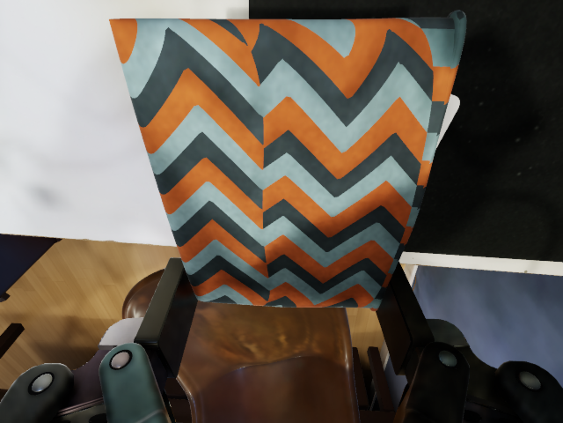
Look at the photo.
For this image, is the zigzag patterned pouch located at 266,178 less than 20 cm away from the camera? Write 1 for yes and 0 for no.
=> 1
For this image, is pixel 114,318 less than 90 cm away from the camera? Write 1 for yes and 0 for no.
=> 0
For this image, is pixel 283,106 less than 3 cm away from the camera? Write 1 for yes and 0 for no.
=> 0
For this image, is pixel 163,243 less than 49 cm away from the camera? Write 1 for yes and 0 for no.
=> 1
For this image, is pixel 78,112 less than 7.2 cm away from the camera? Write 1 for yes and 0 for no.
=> 0
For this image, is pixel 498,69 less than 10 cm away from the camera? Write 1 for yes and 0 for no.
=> 0
